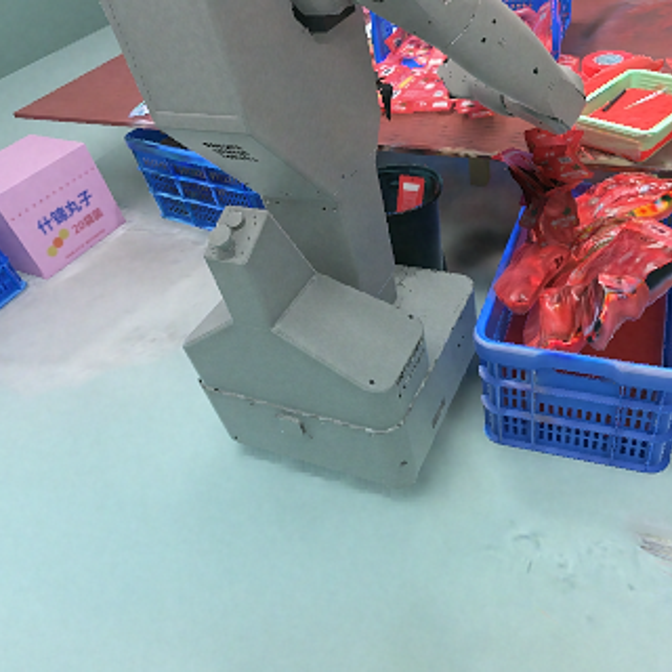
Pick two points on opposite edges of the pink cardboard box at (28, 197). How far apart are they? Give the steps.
Real size: about 45.9 cm
Edges: (2, 150), (66, 266)
Size in the image = sqrt((66 - 2)^2 + (266 - 150)^2) = 132 px
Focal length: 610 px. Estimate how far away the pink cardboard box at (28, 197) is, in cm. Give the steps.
Depth = focal length * real size / size in the image = 610 * 45.9 / 132 = 212.1 cm
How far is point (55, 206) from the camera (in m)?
2.11
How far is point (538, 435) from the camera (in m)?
1.38
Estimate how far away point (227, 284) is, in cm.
103.0
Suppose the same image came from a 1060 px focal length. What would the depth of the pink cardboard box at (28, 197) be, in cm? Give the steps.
Depth = focal length * real size / size in the image = 1060 * 45.9 / 132 = 368.6 cm
